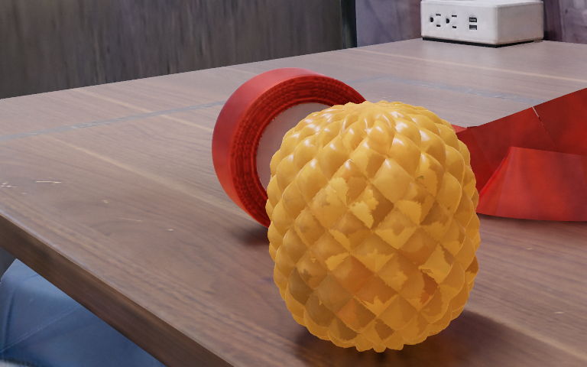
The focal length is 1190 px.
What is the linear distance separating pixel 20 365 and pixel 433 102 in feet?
4.448

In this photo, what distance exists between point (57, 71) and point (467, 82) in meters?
1.490

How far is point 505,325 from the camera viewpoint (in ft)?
1.638

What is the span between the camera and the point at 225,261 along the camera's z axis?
61.5 centimetres

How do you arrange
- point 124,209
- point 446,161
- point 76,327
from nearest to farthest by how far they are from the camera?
point 446,161 → point 124,209 → point 76,327

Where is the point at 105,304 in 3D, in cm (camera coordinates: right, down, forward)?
(-9.6, 6.2, 60.3)

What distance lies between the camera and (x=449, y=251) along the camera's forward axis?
458mm

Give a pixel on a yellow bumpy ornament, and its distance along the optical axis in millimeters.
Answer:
(390,224), 443 millimeters

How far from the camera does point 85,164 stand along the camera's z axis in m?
0.871

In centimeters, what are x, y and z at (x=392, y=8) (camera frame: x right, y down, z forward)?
(13.1, -23.3, 157.4)

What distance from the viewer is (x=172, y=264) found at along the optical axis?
615 mm

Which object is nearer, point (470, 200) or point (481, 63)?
point (470, 200)

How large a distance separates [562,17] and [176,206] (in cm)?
75.2

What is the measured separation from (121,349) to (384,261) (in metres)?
1.767

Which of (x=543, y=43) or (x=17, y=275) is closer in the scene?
(x=543, y=43)

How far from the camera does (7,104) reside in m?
1.174

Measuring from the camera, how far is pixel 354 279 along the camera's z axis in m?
0.448

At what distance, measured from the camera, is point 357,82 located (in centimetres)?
115.9
